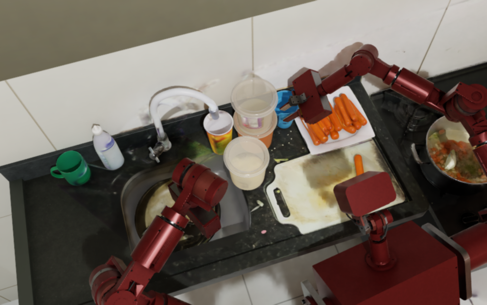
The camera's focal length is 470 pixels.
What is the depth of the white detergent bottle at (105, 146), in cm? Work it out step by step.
Real size ≈ 6.4 cm
Edges: (96, 152), (115, 141)
Size in pixels = √((115 − 96)² + (152 − 141)²) = 22 px
Distance = focal length × real size / size in pixels = 470 × 6.4 / 22 = 136.7 cm
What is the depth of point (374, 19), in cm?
140.5
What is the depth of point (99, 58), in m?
1.191
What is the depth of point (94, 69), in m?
1.217
